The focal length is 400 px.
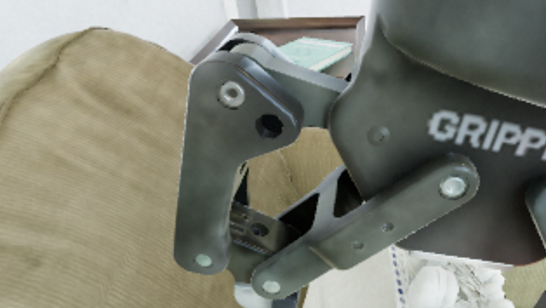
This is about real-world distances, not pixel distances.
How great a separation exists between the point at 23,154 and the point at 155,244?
0.118m

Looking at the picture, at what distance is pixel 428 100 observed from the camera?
80 mm

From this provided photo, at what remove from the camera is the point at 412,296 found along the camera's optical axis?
13.8 cm

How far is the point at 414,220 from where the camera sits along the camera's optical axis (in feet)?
0.285

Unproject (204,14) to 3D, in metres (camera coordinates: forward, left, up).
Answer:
(1.263, 0.148, 0.376)

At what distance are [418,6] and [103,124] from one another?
381 mm

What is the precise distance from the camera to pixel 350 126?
8.7 centimetres

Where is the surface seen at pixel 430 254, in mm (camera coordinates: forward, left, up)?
(98, -44, -27)

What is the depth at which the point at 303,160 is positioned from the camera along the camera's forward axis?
1.854 ft

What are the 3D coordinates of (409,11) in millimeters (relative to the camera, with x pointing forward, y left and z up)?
(66, -24, 23)

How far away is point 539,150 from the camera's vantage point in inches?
3.08

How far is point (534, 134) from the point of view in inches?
3.04

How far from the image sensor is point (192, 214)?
10.4cm

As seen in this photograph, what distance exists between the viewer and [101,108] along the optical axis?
0.424m
